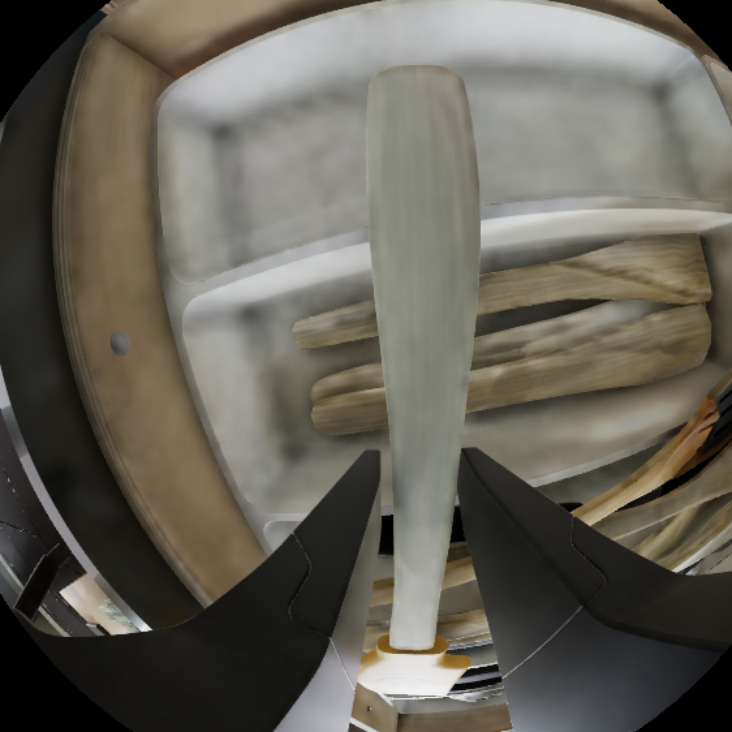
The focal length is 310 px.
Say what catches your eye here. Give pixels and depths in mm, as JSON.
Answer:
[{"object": "large spatula", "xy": [443, 188], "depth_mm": 44}, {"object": "wooden utensil", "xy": [649, 345], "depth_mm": 106}]

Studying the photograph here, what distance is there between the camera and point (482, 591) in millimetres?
50

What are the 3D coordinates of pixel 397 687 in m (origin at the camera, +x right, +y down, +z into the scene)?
(0.015, 0.193, 0.114)

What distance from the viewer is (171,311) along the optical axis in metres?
0.099

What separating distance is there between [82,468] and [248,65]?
15.8 cm

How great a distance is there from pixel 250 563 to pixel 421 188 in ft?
0.488

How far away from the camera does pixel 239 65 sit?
7.7 cm

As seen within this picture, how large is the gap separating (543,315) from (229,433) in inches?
5.69

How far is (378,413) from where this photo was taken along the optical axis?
13.3cm

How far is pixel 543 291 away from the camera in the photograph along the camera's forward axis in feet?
0.370

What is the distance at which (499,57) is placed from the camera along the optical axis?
85mm

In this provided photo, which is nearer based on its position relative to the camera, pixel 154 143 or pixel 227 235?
pixel 154 143

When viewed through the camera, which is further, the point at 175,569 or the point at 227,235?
the point at 227,235

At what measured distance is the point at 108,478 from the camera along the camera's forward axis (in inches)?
2.81

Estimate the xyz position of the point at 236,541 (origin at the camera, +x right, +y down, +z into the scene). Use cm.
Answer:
(-5.6, 7.4, 11.0)

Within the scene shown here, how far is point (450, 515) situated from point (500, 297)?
0.090 meters

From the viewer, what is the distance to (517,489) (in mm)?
50

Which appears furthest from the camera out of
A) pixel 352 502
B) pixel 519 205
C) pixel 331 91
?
pixel 331 91
